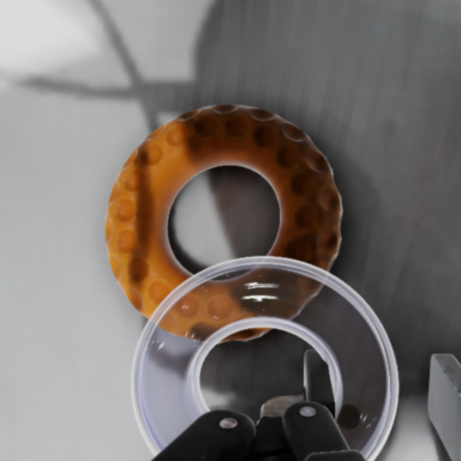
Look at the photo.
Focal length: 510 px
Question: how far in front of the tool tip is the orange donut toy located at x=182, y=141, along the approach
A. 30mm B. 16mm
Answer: A

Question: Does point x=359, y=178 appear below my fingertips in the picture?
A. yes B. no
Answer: B

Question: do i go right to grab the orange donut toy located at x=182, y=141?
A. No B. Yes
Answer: A

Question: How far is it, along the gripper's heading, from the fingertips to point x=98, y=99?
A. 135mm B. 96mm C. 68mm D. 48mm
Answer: C

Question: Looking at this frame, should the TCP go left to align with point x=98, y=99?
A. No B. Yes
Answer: B

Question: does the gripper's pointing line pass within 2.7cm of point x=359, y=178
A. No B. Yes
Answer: A

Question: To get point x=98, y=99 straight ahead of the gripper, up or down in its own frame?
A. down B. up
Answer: B

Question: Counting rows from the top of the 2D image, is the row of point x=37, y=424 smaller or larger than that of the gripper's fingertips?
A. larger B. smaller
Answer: A

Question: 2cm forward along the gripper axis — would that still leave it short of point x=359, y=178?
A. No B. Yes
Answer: B

